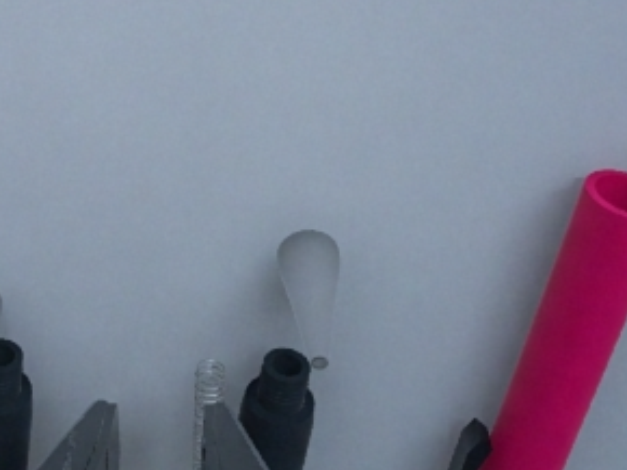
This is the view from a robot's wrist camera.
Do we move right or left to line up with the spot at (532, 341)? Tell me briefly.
Easy: right.

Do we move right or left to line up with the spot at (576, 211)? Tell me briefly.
Easy: right.

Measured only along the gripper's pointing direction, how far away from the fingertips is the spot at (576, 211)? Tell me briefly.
Estimated 1 centimetre.

